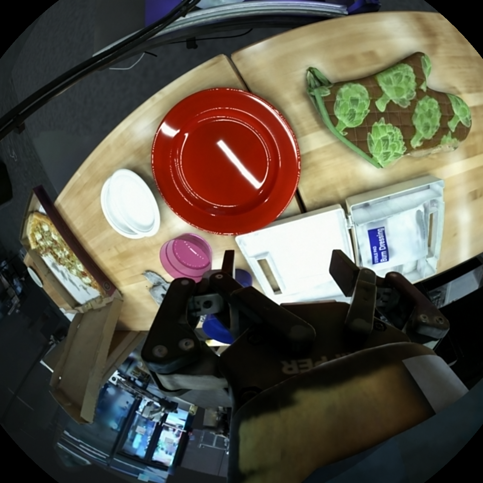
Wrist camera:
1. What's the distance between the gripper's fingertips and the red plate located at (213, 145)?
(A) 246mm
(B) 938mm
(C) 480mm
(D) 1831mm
A
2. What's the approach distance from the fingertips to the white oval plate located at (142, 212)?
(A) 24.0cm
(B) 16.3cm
A
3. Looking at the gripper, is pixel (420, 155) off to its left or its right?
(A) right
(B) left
A
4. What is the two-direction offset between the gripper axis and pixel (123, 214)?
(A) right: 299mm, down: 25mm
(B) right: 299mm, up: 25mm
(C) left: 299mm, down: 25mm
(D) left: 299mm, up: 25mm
C
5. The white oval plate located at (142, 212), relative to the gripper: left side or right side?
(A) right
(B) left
B
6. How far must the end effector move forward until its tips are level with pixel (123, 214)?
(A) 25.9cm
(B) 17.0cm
A
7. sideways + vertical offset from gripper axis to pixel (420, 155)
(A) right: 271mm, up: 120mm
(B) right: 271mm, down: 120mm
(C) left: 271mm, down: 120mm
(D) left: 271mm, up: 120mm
A
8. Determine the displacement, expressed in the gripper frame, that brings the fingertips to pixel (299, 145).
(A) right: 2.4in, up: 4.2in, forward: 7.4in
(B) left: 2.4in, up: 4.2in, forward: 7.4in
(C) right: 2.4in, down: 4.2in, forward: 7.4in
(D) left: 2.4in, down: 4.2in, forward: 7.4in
A
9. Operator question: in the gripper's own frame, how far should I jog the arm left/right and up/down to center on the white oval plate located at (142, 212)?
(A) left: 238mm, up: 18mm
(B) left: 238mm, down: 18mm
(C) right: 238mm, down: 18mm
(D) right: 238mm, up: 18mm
B
